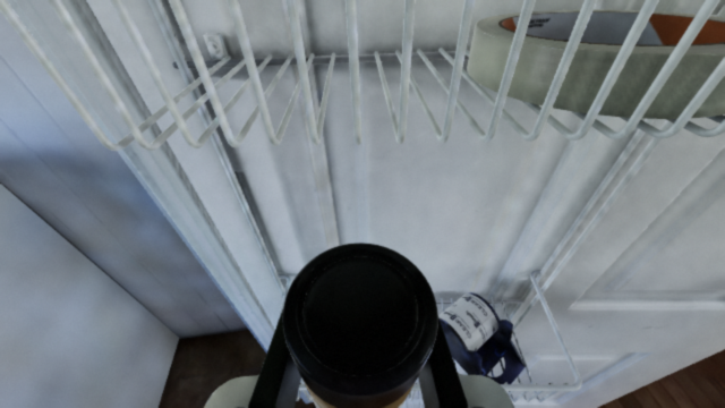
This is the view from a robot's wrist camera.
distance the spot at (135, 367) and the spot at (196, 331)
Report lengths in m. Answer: 0.228 m
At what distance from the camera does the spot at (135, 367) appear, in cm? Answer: 87.0 cm
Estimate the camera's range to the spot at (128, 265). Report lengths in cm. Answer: 80.1 cm
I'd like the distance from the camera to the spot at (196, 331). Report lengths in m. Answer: 1.090 m
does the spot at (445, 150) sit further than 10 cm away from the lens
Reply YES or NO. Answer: YES
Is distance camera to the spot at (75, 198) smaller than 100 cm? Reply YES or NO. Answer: YES
